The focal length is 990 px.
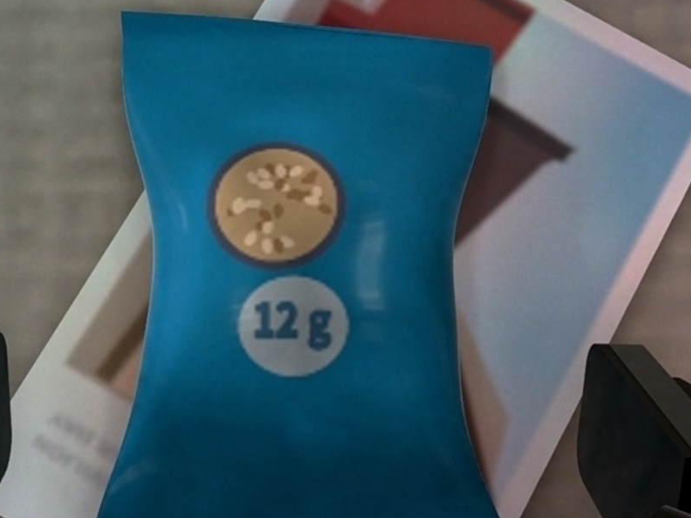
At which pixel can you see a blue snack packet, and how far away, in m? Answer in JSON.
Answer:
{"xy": [317, 436], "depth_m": 0.169}

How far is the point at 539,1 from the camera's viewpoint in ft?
0.68

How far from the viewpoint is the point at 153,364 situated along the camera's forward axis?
0.17m

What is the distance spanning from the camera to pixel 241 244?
0.17 metres

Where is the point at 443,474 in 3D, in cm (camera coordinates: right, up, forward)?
(1.7, -3.7, 17.2)

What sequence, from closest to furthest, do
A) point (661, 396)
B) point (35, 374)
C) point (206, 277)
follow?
point (661, 396) < point (206, 277) < point (35, 374)

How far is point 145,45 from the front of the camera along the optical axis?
184 mm

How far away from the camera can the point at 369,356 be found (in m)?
0.17

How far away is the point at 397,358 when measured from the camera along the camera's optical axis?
168 mm

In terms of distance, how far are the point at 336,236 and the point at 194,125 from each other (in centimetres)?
3.4

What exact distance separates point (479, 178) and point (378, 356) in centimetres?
5.0

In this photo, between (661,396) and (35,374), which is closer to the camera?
(661,396)

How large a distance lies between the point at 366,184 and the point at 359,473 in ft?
0.16

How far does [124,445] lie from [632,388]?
0.286 feet

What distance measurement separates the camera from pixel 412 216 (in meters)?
0.17

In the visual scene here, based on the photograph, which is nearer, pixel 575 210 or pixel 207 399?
pixel 207 399

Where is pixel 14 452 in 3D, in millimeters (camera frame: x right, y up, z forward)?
(-61, -36, 183)

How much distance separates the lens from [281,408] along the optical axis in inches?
6.59
